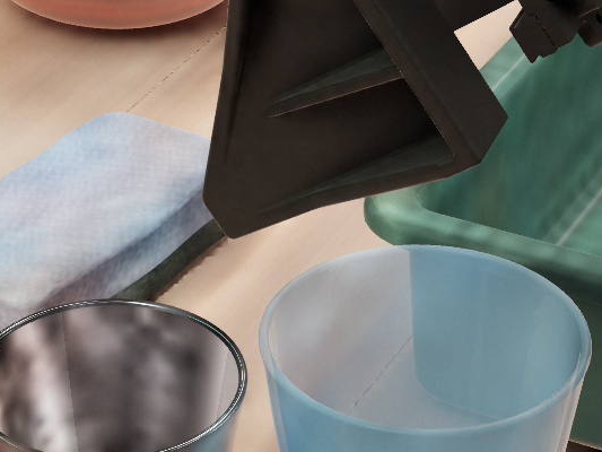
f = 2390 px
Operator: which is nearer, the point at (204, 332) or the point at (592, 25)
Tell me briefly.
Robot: The point at (592, 25), by the look of it.
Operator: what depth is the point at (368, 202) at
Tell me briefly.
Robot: Roughly 0.672 m from the viewpoint.
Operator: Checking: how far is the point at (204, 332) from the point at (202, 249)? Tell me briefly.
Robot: roughly 0.171 m
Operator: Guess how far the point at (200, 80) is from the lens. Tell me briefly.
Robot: Depth: 0.879 m.
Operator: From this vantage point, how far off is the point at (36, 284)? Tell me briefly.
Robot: 0.716 m from the camera.
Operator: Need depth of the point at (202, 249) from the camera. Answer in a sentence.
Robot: It's 0.777 m away.
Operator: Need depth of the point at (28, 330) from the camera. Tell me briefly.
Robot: Maybe 0.609 m.
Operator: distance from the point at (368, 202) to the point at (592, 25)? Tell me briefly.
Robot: About 0.189 m.
